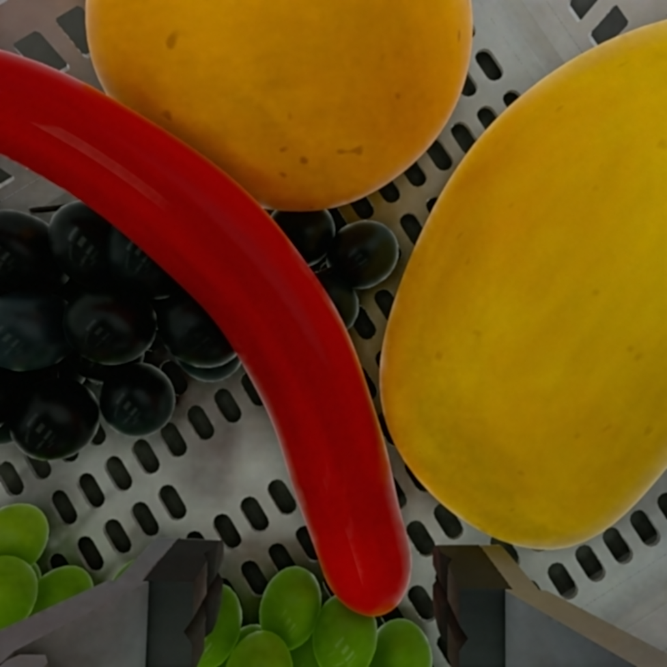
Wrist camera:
Question: how do i move the hand so it points straight at point (x=596, y=15), left/right and up/down
Answer: 7 cm right / 14 cm up.

Question: Relative to my fingertips, how far to the side is point (x=6, y=464)?
Answer: 10 cm left.

Question: the 3d offset from hand to point (x=296, y=594) in hand frame
Answer: 1 cm left / 1 cm down / 1 cm forward.

